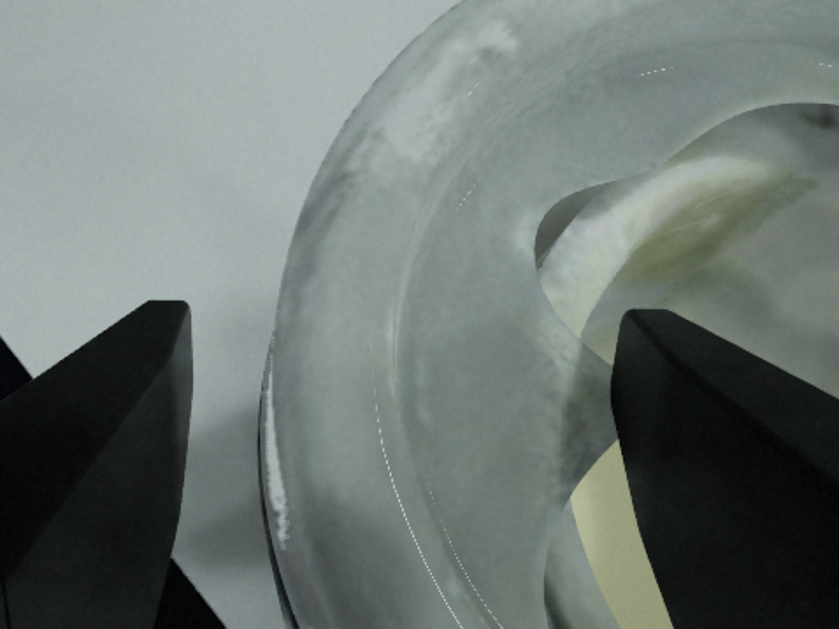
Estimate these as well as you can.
how far to the spot at pixel [832, 27] from gripper tips in each direction
Answer:
47 millimeters to the right, then 26 millimeters up, then 26 millimeters forward
How much should the hand move in the plane perpendicular to the gripper's axis to point right at the spot at pixel [666, 2]?
Answer:
27 millimeters to the right, then 30 millimeters up
In the approach direction, what's the distance between the fingertips and the spot at pixel [65, 224]?
Answer:
214 millimeters
Operator check: the spot at pixel [65, 224] left or right of TCP?
Answer:
left
After a 50 millimeters push forward along its pointing axis, is the end effector still shy of the spot at pixel [666, 2]?
Answer:
no
